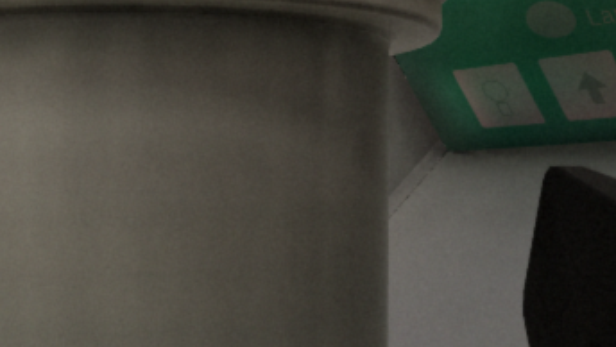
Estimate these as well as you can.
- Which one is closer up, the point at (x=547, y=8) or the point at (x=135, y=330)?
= point at (x=135, y=330)
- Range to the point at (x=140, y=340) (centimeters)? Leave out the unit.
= 6
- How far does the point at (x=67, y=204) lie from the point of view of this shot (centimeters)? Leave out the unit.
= 6
